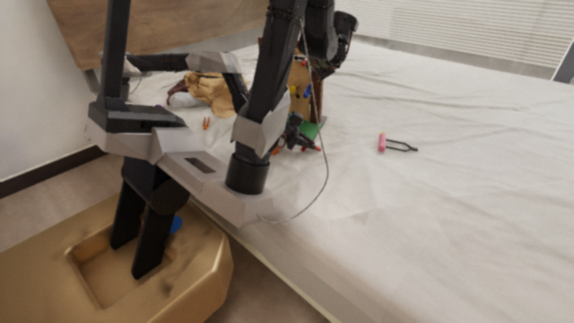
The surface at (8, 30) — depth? 121.4cm.
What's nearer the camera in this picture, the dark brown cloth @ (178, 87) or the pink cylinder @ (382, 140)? The pink cylinder.
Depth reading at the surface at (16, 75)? 128.9cm.
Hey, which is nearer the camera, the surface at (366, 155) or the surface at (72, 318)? The surface at (72, 318).
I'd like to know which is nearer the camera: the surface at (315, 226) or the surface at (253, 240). The surface at (315, 226).
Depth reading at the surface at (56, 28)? 132.2cm.
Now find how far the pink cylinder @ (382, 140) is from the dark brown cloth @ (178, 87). 91.7cm.
